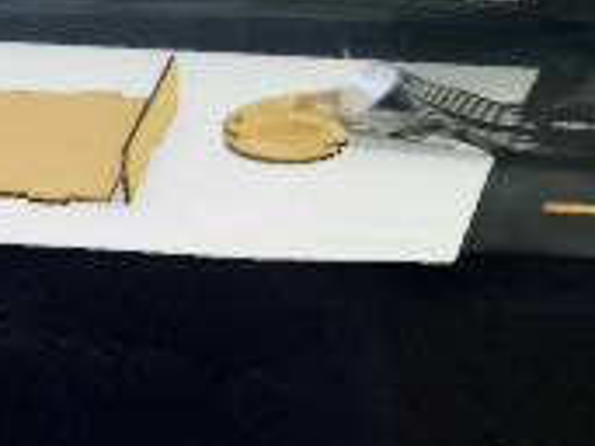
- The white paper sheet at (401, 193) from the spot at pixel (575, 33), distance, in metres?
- approx. 0.12 m
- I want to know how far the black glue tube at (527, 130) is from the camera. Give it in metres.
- approx. 2.26 m
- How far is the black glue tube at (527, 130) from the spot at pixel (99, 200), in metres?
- approx. 0.16 m
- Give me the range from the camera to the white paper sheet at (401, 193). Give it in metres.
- approx. 2.22 m
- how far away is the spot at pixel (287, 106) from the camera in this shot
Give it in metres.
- approx. 2.29 m
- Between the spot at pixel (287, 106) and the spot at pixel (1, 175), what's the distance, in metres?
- approx. 0.12 m
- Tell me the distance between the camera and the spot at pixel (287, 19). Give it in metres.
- approx. 2.32 m
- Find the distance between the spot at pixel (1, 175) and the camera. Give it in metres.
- approx. 2.24 m
